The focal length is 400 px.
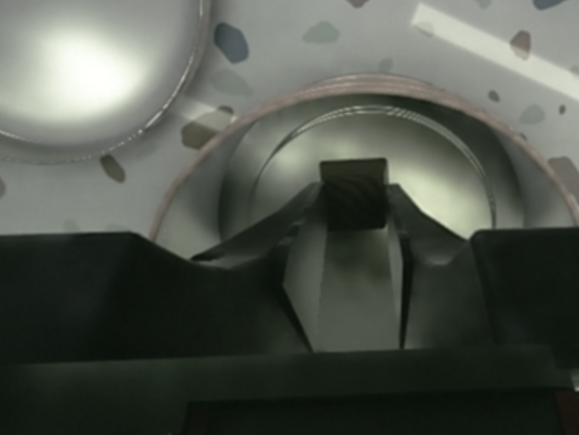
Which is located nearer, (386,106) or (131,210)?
(386,106)

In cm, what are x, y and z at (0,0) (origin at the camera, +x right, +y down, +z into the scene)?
(-10.2, -8.2, 17.5)

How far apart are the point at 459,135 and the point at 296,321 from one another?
100 millimetres

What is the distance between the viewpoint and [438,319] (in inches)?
2.17

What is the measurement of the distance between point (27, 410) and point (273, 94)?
0.481 ft

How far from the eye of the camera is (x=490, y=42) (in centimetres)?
13.8

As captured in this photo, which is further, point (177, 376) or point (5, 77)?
point (5, 77)

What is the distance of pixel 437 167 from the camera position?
0.155 meters

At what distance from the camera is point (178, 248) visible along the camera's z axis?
5.95 inches

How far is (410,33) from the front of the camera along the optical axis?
0.144 m

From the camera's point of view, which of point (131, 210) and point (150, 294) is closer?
point (150, 294)

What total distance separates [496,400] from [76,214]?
20.6 centimetres

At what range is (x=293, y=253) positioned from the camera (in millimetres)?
91

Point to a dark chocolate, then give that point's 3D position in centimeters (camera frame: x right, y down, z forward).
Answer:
(346, 199), at (2.4, -0.7, 14.9)

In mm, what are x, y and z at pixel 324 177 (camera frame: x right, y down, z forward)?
(15, -15, 147)

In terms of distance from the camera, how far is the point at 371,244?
0.174 m

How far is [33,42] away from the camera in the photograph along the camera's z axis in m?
0.178

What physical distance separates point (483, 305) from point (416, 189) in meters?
0.135
